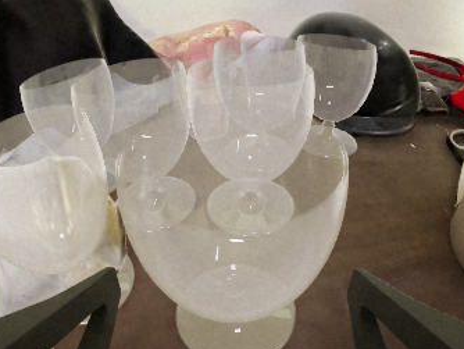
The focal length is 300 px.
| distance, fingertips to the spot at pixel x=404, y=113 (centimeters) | 33 |
